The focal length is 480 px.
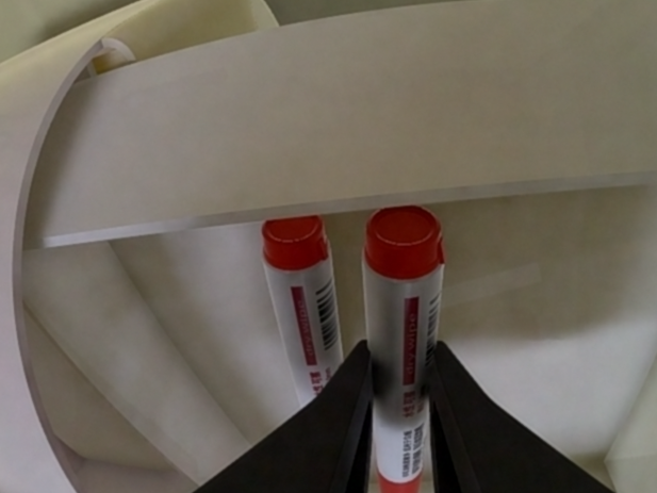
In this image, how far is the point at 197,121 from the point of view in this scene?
7.8 centimetres

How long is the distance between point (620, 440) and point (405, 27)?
18.7 centimetres

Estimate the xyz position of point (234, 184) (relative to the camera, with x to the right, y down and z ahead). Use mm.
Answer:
(-14, -9, 70)

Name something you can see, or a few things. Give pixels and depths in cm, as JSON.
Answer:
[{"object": "red capped marker", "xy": [393, 281], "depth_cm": 8.3}]

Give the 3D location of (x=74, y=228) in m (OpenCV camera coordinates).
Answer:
(-0.045, -0.003, 0.077)

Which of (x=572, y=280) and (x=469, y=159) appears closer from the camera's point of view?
(x=469, y=159)

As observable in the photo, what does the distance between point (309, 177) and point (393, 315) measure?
0.035 m

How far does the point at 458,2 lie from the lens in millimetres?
76

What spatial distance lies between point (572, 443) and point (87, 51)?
0.219 m

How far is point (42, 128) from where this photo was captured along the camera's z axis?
7.9 cm

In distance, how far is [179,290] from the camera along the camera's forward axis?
5.27 inches

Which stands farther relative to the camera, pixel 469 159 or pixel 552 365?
pixel 552 365

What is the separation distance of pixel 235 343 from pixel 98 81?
8.8cm

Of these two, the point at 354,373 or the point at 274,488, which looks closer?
the point at 274,488

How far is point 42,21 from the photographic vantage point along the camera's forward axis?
0.241 meters

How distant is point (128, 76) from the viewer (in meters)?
0.091

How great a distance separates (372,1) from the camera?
0.718 ft

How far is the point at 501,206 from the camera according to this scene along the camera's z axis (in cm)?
10.1
